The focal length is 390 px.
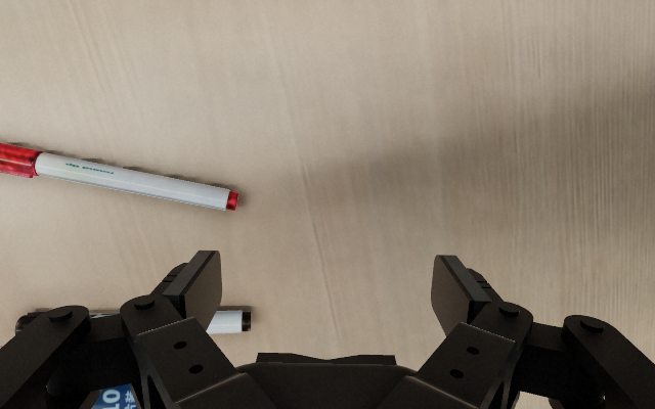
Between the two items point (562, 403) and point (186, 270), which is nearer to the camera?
point (562, 403)

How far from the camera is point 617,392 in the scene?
79mm

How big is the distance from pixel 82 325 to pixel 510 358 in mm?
99

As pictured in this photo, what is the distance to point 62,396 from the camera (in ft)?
0.322

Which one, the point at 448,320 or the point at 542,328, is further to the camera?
the point at 448,320

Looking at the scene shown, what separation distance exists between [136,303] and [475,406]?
0.083 meters

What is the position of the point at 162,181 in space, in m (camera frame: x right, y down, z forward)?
(-0.099, -0.014, 0.237)

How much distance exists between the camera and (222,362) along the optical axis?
0.247 feet

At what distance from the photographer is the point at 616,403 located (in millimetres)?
79

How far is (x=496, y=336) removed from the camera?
0.280 ft

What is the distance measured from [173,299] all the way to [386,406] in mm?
73

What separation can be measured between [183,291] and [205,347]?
3.8 cm

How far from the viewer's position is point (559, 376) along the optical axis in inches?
3.89

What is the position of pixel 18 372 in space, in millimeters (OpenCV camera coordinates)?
(-62, 34, 79)

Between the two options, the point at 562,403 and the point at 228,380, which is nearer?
the point at 228,380

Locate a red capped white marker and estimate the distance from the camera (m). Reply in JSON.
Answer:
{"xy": [97, 178], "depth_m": 0.230}

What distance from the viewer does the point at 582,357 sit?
91 millimetres

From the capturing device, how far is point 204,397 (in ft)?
0.208
